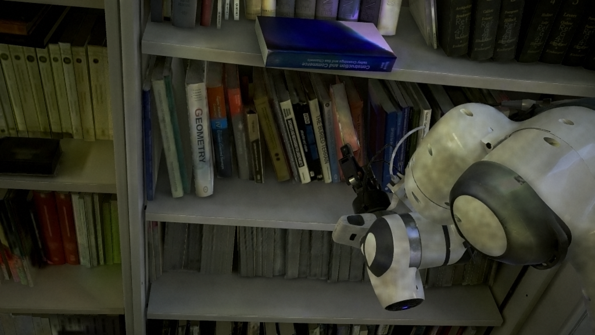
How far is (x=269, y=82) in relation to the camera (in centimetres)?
124.2

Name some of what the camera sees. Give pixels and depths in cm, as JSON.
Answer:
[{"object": "dark volume", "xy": [570, 59], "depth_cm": 111.8}, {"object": "thick blue book", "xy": [362, 52], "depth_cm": 96.6}, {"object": "pale green manual", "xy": [165, 118], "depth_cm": 110.3}]

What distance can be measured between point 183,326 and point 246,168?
49.9cm

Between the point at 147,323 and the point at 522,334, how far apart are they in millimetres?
1010

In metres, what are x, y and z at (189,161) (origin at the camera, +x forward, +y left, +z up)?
(1.266, 0.243, 0.012)

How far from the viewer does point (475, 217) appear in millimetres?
531

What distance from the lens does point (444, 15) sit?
1.067 meters

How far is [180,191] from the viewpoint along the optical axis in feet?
4.010

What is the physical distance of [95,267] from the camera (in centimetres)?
147.2

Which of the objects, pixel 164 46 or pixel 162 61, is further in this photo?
pixel 162 61

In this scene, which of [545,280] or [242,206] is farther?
[545,280]

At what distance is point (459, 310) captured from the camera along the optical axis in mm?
1541

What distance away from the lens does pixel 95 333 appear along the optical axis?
1582mm

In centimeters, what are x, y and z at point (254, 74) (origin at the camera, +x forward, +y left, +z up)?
(126.3, 9.7, 20.8)

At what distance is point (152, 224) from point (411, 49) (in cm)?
72.4

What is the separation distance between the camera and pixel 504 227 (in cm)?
51.2

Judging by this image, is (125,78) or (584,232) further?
(125,78)

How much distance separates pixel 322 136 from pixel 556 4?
53.0 cm
